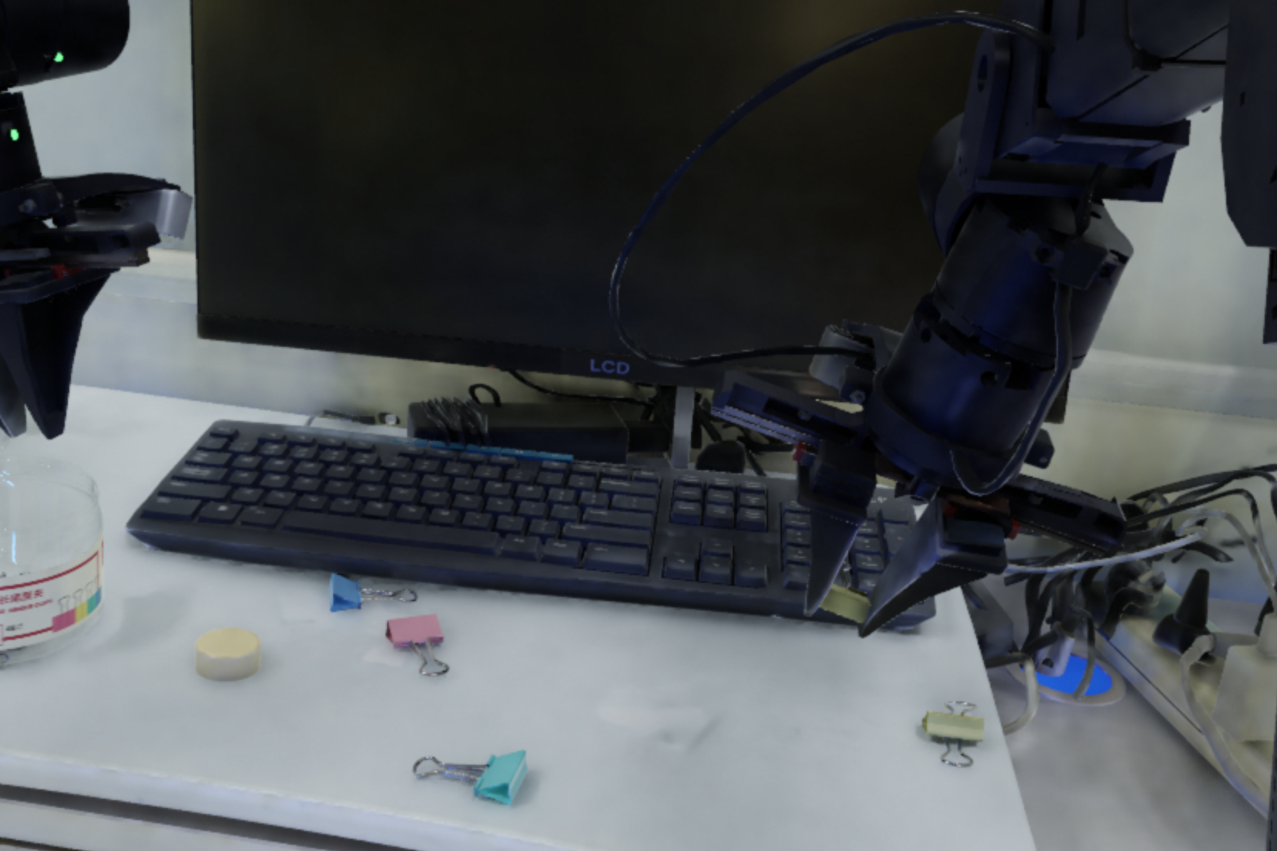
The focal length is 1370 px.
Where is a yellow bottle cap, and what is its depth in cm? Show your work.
Pixel: (221, 649)
Edges: (194, 654), (260, 654)
Apparent size = 260 − 194 = 66 px
Physical size ≈ 3.0 cm
Distance = focal length × physical size ÷ apparent size = 1370 × 3.0 ÷ 66 = 62.3 cm
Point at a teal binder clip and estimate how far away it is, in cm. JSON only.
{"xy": [498, 780], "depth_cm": 56.0}
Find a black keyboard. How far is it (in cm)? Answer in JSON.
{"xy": [492, 517], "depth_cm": 78.1}
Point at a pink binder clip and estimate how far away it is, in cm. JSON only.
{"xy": [409, 629], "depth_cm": 68.0}
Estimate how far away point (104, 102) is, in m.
0.963
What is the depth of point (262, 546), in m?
0.741
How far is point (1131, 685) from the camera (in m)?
0.818
